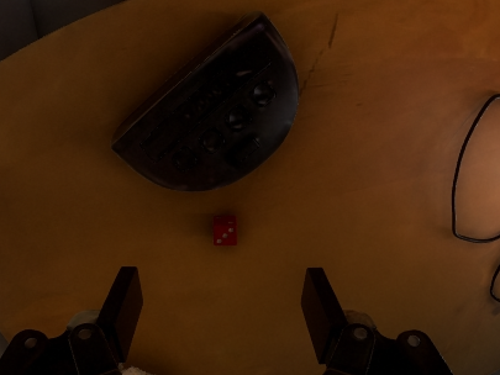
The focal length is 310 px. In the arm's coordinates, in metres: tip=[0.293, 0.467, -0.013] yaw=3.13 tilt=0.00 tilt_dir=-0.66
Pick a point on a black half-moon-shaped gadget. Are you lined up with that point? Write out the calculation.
Black half-moon-shaped gadget: at (199, 144)
Spot straight below the gripper: (221, 231)
Gap right in the picture ≈ -0.010 m
Gap up in the picture ≈ 0.056 m
Picture right, in the arm's axes = (cos(yaw), sin(yaw)) = (cos(3.13), sin(3.13)) = (-1.000, 0.012)
Picture up, in the arm's axes = (-sin(yaw), cos(yaw)) = (-0.012, -1.000)
Move = gap right × picture right + gap up × picture up = -0.010 × (-1.000, 0.012) + 0.056 × (-0.012, -1.000) = (0.009, -0.056) m
Target = tip + move = (0.293, 0.467) + (0.009, -0.056) = (0.302, 0.411) m
Length of the move = √(0.009² + (-0.056)²) = 0.057 m
Lined up (within 0.02 m)? 0.057 ≥ 0.02, so no
